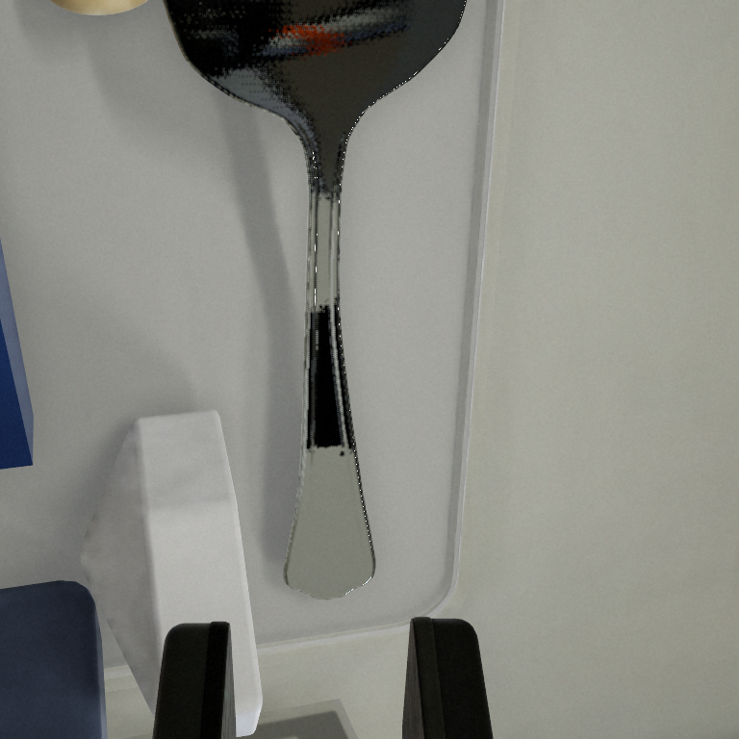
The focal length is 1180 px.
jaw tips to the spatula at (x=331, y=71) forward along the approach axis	8.6 cm
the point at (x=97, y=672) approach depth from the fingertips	6.7 cm
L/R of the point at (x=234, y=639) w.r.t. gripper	left
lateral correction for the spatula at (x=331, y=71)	right 0.2 cm
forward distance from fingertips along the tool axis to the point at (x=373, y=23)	8.8 cm
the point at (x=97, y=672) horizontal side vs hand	left
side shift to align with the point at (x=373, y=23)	right 0.8 cm
